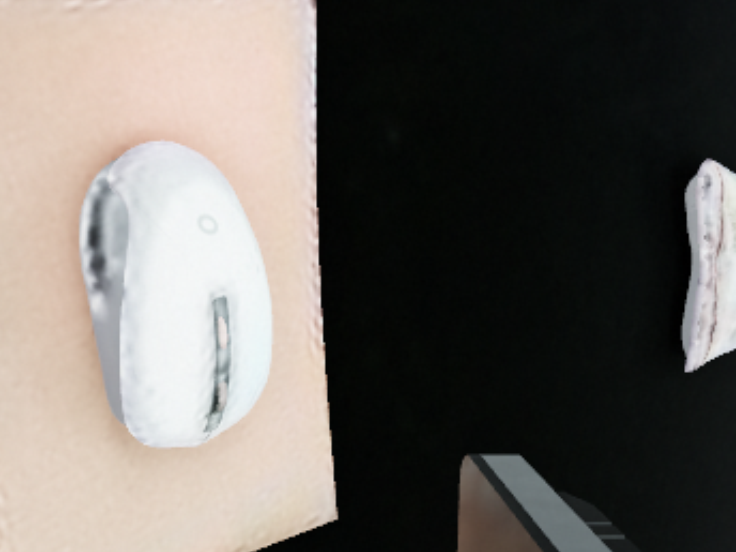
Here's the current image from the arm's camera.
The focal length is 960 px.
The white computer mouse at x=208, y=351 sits 0.297 metres from the camera.
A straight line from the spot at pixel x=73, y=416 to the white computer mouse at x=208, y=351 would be 0.053 metres long.
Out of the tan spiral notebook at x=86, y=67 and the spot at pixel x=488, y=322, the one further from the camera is the spot at pixel x=488, y=322.
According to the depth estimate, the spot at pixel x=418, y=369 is 0.425 metres from the camera.
